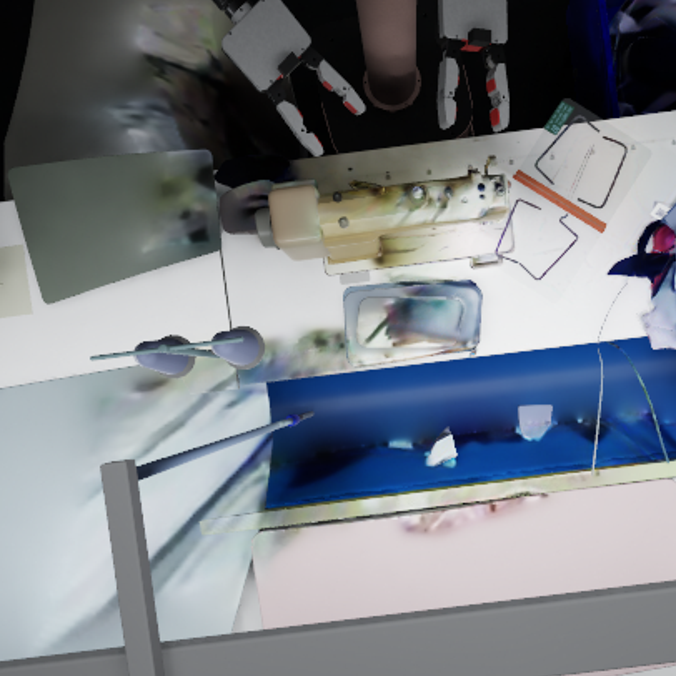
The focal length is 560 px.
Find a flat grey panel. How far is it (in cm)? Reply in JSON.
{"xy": [109, 207], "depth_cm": 136.5}
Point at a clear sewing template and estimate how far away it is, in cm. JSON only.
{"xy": [571, 222], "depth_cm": 137.1}
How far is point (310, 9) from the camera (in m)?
2.105
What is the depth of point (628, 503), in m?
1.377
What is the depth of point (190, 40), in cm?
166.2
